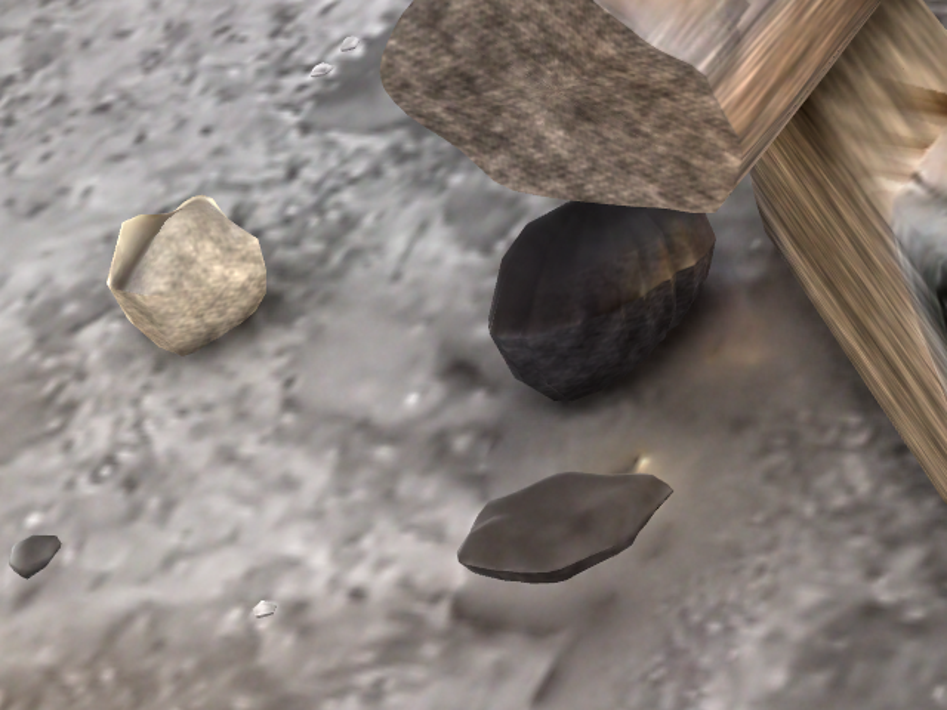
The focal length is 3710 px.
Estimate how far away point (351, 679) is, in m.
0.890
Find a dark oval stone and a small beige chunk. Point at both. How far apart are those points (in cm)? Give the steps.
Dark oval stone: at (642, 269), depth ≈ 93.7 cm
Small beige chunk: at (173, 256), depth ≈ 97.7 cm
Offset across the image ≈ 12.2 cm
Depth offset = 97.7 - 93.7 = 4.0 cm
Distance = sqrt(offset across the image^2 + depth offset^2) = sqrt(12.2^2 + 4.0^2) = 12.8 cm
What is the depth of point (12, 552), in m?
0.943
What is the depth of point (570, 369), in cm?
93.4
